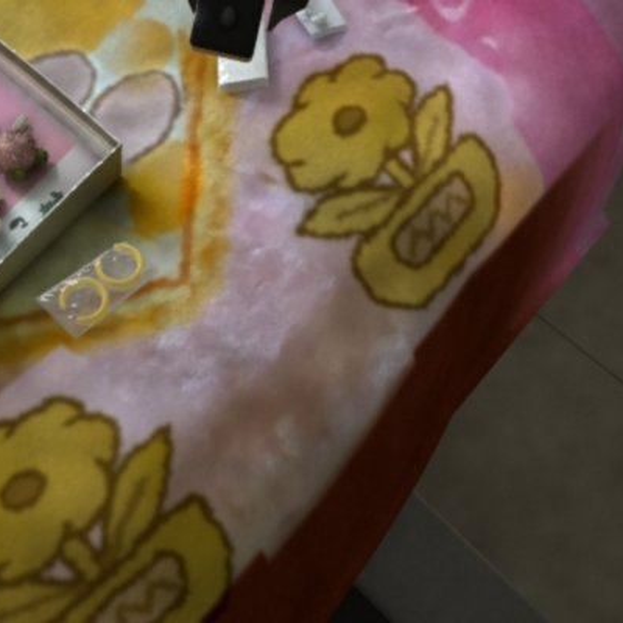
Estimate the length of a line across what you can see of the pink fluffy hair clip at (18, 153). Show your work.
Physical size ≈ 3.3 cm
Endpoints: (3, 132), (30, 168)
Apparent size = √((30 − 3)² + (168 − 132)²) = 45 px
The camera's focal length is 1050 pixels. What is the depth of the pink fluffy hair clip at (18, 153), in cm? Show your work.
Depth = focal length × physical size ÷ apparent size = 1050 × 3.3 ÷ 45 = 77.0 cm
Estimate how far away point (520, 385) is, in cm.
145.7
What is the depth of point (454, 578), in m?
1.154
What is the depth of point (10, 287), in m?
0.788
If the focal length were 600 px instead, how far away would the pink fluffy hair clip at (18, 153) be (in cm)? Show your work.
Depth = focal length × physical size ÷ apparent size = 600 × 3.3 ÷ 45 = 44.0 cm
